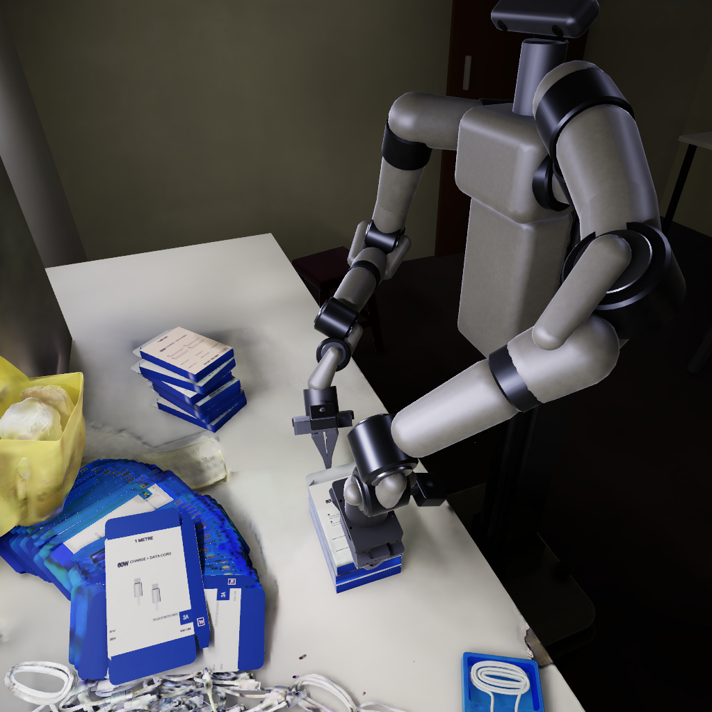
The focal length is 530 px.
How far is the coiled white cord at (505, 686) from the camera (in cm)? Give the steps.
Actual size ~ 6.5 cm
Edges: (475, 686), (529, 686)
Size in pixels = 529 - 475 = 54 px
Depth = focal length * actual size / size in pixels = 530 * 6.5 / 54 = 63.8 cm
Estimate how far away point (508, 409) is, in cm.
48.6
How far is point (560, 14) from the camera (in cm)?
63.6
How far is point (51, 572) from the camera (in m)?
0.713
